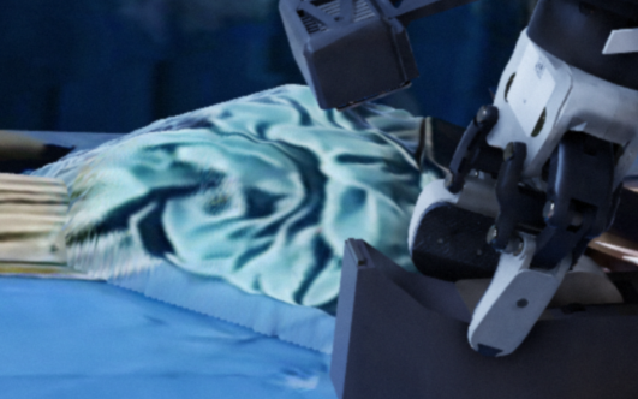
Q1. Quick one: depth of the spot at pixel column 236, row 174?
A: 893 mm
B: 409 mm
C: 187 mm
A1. A

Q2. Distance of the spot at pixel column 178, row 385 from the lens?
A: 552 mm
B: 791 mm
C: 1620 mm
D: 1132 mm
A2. B

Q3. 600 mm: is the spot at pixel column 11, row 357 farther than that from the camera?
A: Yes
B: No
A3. A

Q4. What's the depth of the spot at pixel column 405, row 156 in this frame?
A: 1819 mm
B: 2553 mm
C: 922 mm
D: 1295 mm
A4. C

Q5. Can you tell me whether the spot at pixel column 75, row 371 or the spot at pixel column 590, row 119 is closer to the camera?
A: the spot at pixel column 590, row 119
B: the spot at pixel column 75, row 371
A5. A

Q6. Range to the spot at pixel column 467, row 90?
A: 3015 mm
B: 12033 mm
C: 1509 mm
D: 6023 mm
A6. C

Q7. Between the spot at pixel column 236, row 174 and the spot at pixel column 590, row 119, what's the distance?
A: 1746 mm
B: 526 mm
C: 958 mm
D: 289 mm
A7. D

